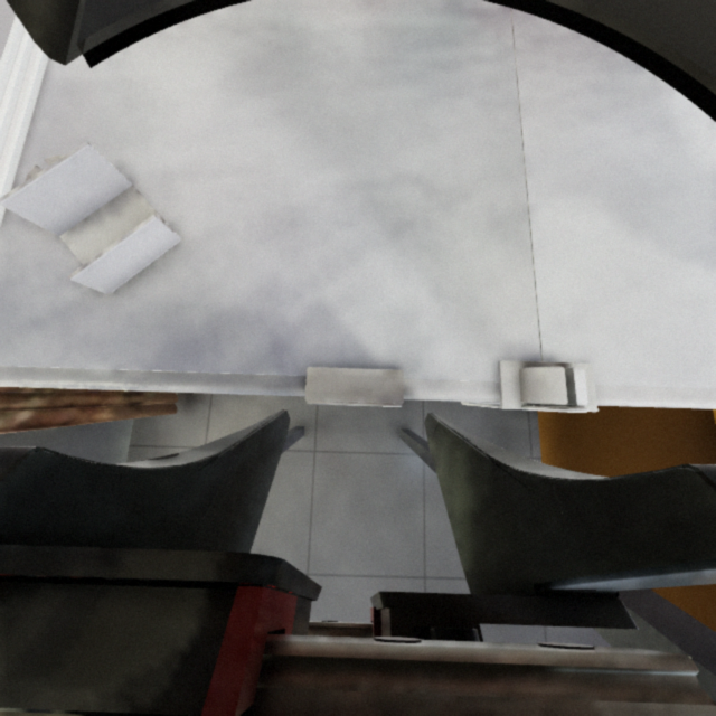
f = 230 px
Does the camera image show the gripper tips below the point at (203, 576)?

Nope.

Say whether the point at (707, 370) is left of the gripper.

nope

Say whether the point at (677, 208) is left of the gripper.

nope

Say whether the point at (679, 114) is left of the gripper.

nope

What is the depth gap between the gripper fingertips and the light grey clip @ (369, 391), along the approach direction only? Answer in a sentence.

Along the tool axis, the light grey clip @ (369, 391) sits beyond the tool tip by 0.9 centimeters.

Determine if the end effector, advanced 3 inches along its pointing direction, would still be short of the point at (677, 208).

yep

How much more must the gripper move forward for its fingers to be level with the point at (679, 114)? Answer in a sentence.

The gripper's remaining advance to be level with the point at (679, 114) is 19.0 centimeters.

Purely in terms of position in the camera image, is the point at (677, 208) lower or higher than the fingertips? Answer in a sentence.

In the camera image, the point at (677, 208) appears higher than the fingertips.

